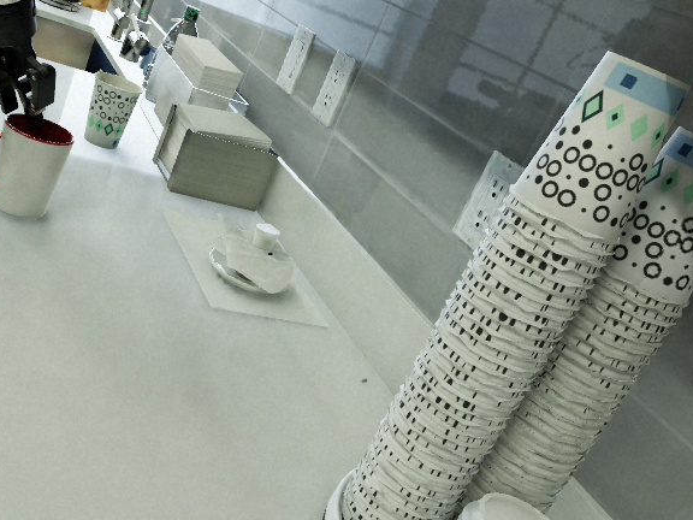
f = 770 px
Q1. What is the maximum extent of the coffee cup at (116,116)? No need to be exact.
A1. roughly 13 cm

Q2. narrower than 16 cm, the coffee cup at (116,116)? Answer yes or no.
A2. yes

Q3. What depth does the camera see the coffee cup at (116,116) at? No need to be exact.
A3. roughly 133 cm

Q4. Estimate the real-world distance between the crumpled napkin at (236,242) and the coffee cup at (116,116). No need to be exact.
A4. roughly 42 cm

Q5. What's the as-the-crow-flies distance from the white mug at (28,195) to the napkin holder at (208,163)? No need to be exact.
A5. roughly 38 cm

